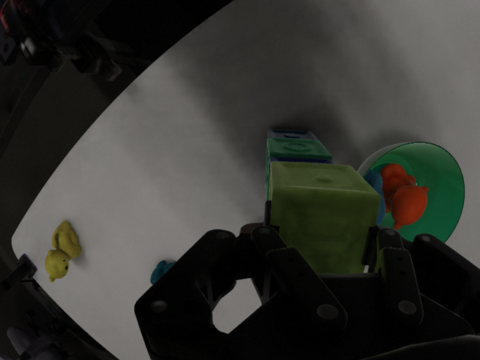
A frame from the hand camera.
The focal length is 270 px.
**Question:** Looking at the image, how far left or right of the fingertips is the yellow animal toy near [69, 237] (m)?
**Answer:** 0.348 meters to the left

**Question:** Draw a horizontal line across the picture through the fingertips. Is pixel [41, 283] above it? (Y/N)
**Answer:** N

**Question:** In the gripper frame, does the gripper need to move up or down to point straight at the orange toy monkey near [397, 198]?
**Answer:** down

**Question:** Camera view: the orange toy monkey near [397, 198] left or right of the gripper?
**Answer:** right

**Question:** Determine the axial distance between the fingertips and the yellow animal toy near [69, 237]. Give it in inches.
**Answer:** around 6.3 inches

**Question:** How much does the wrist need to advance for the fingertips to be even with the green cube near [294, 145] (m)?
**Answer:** around 0.103 meters

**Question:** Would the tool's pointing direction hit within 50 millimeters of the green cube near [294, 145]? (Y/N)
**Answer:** Y

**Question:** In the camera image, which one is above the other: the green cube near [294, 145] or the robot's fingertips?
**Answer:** the green cube near [294, 145]

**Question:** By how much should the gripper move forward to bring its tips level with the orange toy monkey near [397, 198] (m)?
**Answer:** around 0.114 meters

